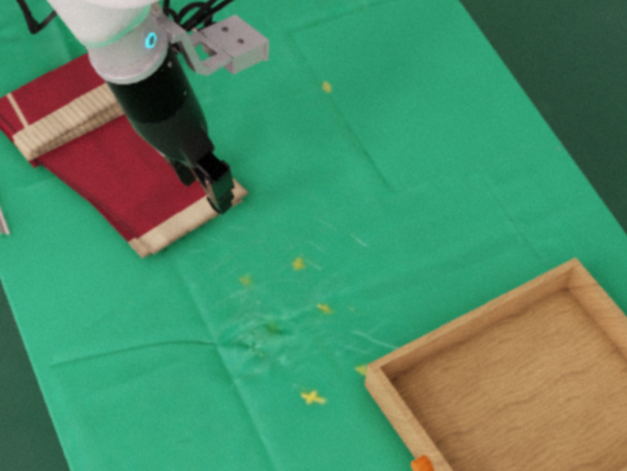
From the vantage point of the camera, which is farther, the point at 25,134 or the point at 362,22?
the point at 362,22

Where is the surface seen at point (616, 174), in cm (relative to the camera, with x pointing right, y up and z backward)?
(53.2, 10.6, -220.0)

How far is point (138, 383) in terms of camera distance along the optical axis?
1.149 meters

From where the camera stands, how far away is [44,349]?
1167 mm

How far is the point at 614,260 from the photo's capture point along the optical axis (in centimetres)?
124.3

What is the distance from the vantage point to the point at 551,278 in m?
1.181

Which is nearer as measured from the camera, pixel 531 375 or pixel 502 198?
pixel 531 375

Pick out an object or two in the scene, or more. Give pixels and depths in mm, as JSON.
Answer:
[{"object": "box", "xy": [590, 387], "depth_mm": 1154}]

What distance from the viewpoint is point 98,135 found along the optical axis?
1307 mm

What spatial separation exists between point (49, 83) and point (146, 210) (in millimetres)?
196

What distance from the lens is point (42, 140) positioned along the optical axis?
128.9 cm

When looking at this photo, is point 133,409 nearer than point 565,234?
Yes

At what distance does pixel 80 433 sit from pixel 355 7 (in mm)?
600

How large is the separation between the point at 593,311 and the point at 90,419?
47.9cm

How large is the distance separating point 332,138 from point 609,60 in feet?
3.900

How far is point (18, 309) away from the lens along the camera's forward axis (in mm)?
1191

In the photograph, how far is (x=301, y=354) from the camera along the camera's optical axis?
117.1cm

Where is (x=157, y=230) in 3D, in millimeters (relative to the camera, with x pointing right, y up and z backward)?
(-154, 5, -1238)
